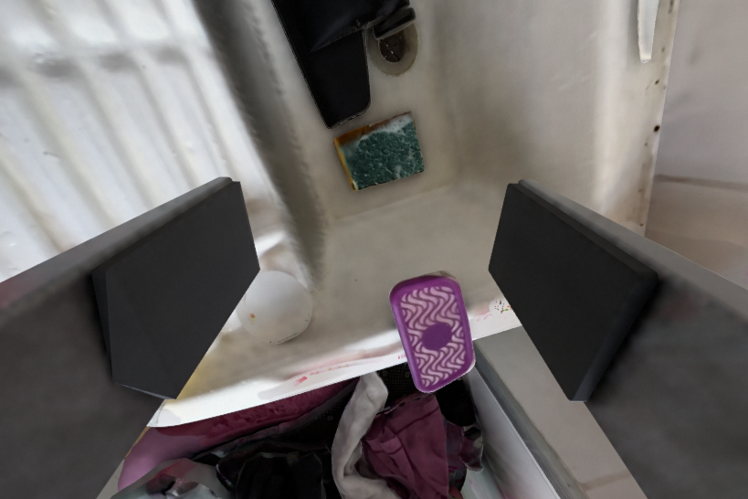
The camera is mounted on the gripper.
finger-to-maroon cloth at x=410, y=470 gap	40.8 cm
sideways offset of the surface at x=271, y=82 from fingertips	12.7 cm to the left
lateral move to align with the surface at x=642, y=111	18.6 cm to the right
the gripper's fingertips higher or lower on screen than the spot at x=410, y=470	higher
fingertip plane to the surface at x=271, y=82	35.9 cm
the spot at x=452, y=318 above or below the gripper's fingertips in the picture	below
